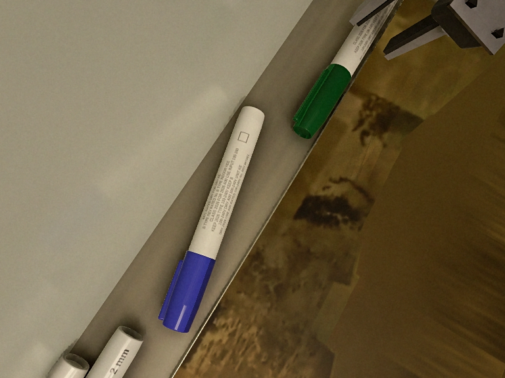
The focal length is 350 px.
### I'm about to grab the marker near [230, 167]. How wide is it?
Around 1.6 cm

### The length of the marker near [230, 167] is what?
Around 9.4 cm

### At what distance from the camera does the marker near [230, 167] appear?
Around 20.8 cm

